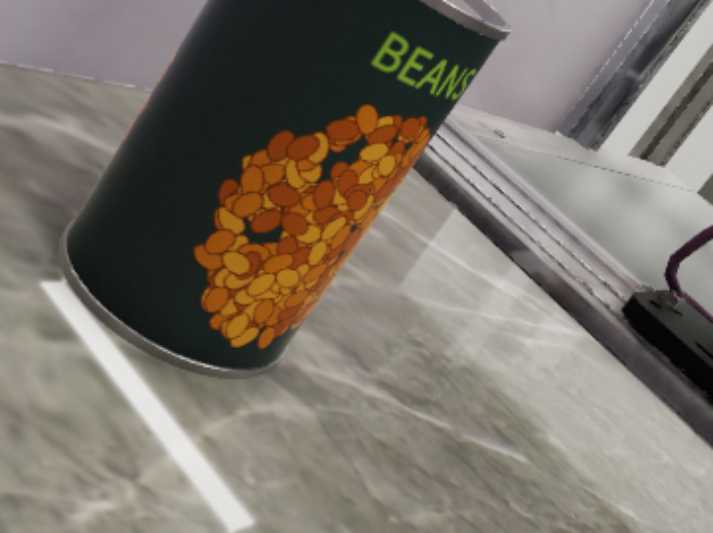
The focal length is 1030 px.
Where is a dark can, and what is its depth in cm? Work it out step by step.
Position in the image: (372, 44)
Edges: (164, 72), (378, 215)
Size in pixels = √((378 - 164)² + (215 - 72)²) = 257 px
Physical size ≈ 6.1 cm
Depth = focal length × physical size / size in pixels = 1030 × 6.1 / 257 = 24.4 cm
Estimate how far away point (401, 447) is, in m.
0.28
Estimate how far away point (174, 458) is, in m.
0.22
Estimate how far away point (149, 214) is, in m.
0.24
